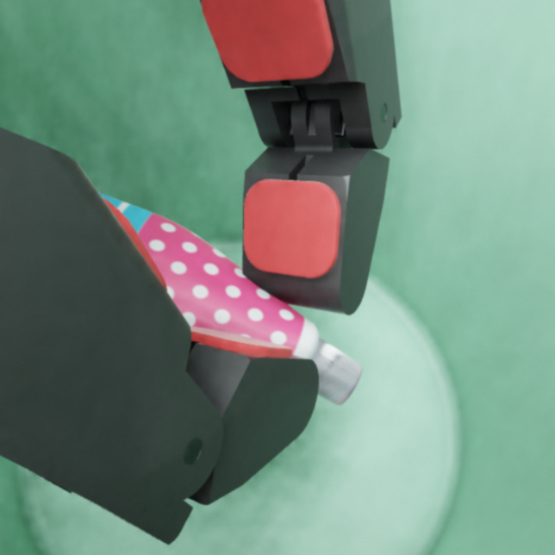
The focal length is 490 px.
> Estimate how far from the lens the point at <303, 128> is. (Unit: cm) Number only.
16.8
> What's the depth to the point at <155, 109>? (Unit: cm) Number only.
24.6
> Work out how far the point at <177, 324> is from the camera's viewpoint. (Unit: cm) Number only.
9.0
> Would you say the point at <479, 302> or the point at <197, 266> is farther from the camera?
point at <479, 302>
